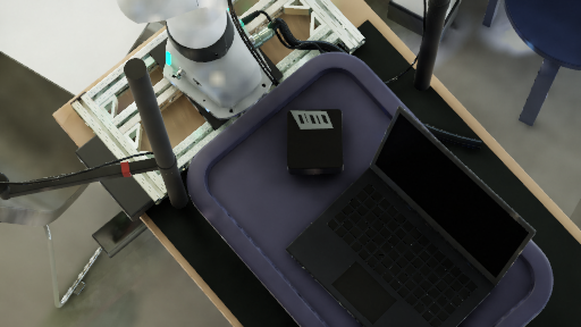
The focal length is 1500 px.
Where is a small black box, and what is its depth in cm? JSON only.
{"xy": [319, 133], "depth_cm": 263.6}
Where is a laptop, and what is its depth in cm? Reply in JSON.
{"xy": [410, 218], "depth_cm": 261.1}
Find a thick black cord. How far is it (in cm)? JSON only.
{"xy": [278, 21], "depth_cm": 284.7}
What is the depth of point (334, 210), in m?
2.62
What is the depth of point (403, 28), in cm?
383.4
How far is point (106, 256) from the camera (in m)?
3.69
